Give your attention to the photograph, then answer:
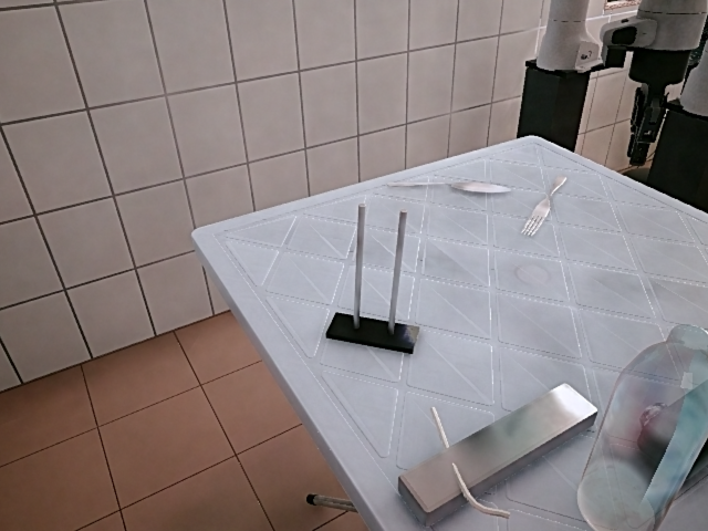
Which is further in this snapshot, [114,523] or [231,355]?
[231,355]

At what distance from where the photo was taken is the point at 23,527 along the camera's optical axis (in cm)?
135.4

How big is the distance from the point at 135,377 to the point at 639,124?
1.545m

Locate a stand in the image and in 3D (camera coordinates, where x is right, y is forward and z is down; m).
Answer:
(381, 329), at (0.036, 0.746, 0.085)

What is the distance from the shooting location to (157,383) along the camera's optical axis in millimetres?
1732

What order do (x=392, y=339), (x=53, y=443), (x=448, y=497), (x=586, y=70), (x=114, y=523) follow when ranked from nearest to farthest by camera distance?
(x=448, y=497), (x=392, y=339), (x=114, y=523), (x=53, y=443), (x=586, y=70)

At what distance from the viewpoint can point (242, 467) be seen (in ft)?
4.835

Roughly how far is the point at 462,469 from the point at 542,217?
0.569 m

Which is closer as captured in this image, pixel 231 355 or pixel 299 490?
pixel 299 490

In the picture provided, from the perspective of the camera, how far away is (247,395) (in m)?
1.679

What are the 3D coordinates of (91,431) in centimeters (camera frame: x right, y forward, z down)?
(-73.7, 158.4, 46.8)

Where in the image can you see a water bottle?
(657,456)

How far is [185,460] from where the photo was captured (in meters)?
1.495

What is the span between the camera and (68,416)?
163.4 cm

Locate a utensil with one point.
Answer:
(480, 186)

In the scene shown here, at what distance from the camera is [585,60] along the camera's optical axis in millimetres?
1734

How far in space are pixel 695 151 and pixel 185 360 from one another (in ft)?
5.183

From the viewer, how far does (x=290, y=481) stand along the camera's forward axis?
1.432 meters

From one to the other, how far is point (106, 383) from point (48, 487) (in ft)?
1.181

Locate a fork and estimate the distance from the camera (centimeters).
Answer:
(542, 211), 100.0 centimeters

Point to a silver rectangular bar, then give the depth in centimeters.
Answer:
(565, 410), 60.4 centimeters

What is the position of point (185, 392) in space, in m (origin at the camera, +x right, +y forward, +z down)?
(-0.508, 1.698, 0.382)
